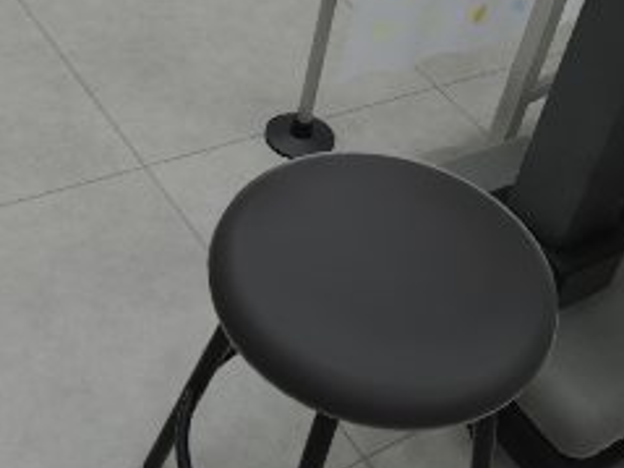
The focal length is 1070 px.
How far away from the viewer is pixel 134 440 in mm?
1340

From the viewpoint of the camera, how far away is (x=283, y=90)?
1.90 m

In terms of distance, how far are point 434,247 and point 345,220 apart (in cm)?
8.5

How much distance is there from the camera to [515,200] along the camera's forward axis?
1.33 meters

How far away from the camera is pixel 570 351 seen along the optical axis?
1296mm

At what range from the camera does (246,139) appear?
5.849 ft

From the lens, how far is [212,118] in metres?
1.81

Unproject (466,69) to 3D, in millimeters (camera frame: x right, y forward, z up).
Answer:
(303, 2051, 323)

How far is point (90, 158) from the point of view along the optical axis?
5.535 ft

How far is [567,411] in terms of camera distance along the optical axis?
124.7 cm

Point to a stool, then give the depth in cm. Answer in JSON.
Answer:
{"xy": [387, 275], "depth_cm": 94.4}

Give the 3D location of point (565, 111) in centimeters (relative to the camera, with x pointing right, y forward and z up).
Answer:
(29.4, 120.7, 14.2)
